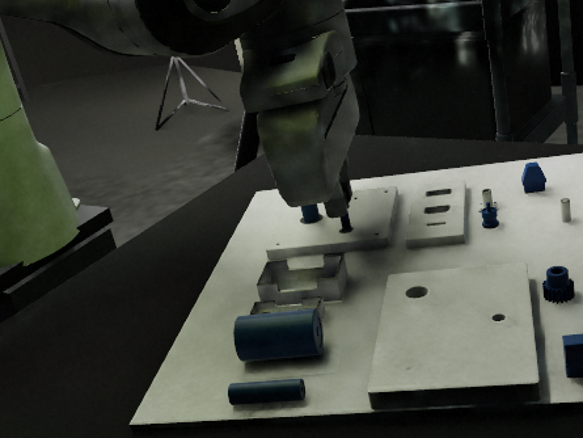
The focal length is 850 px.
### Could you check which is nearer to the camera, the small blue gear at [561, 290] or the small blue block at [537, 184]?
the small blue gear

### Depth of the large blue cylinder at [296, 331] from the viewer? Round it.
59 centimeters

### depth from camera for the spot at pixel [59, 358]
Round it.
69 centimeters

